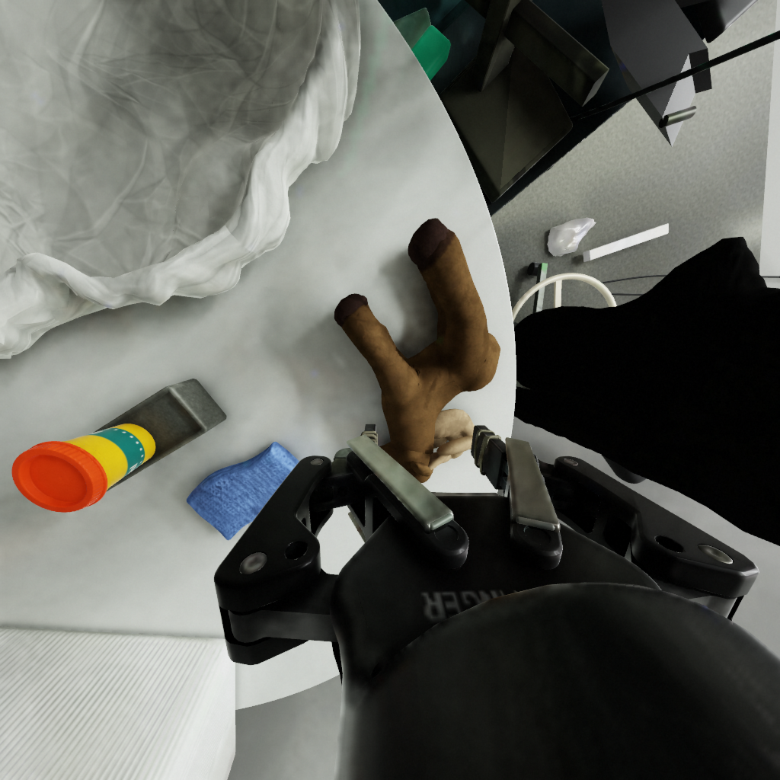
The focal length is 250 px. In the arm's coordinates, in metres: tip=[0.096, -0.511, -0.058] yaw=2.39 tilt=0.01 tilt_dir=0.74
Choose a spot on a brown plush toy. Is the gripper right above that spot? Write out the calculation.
Brown plush toy: pixel (411, 391)
Where the gripper would land: (415, 417)
Offset right in the picture ≈ -0.005 m
Offset up in the picture ≈ 0.023 m
Picture right, in the arm's axes = (cos(yaw), sin(yaw)) = (cos(2.39), sin(2.39)) = (-0.731, 0.683)
Picture up, in the arm's axes = (-sin(yaw), cos(yaw)) = (-0.683, -0.731)
Move = offset right * picture right + offset up * picture up = -0.005 * (-0.731, 0.683) + 0.023 * (-0.683, -0.731) = (-0.012, -0.020) m
New position = tip + move = (0.096, -0.511) + (-0.012, -0.020) = (0.084, -0.531) m
Length of the move = sqrt((-0.012)^2 + (-0.020)^2) = 0.023 m
Lined up (within 0.02 m)? 0.023 >= 0.02, so no
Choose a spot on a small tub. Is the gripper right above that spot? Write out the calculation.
Small tub: pixel (108, 444)
Where the gripper would land: (415, 417)
Offset right in the picture ≈ -0.228 m
Offset up in the picture ≈ -0.018 m
Picture right, in the arm's axes = (cos(yaw), sin(yaw)) = (cos(2.39), sin(2.39)) = (-0.731, 0.683)
Picture up, in the arm's axes = (-sin(yaw), cos(yaw)) = (-0.683, -0.731)
Move = offset right * picture right + offset up * picture up = -0.228 * (-0.731, 0.683) + (-0.018) * (-0.683, -0.731) = (0.179, -0.143) m
New position = tip + move = (0.096, -0.511) + (0.179, -0.143) = (0.275, -0.654) m
Length of the move = sqrt(0.179^2 + (-0.143)^2) = 0.229 m
Lined up (within 0.02 m)? 0.229 >= 0.02, so no
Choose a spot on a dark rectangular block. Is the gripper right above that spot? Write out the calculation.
Dark rectangular block: pixel (183, 424)
Where the gripper would land: (415, 417)
Offset right in the picture ≈ -0.199 m
Offset up in the picture ≈ -0.017 m
Picture right, in the arm's axes = (cos(yaw), sin(yaw)) = (cos(2.39), sin(2.39)) = (-0.731, 0.683)
Picture up, in the arm's axes = (-sin(yaw), cos(yaw)) = (-0.683, -0.731)
Move = offset right * picture right + offset up * picture up = -0.199 * (-0.731, 0.683) + (-0.017) * (-0.683, -0.731) = (0.157, -0.123) m
New position = tip + move = (0.096, -0.511) + (0.157, -0.123) = (0.253, -0.634) m
Length of the move = sqrt(0.157^2 + (-0.123)^2) = 0.199 m
Lined up (within 0.02 m)? 0.199 >= 0.02, so no
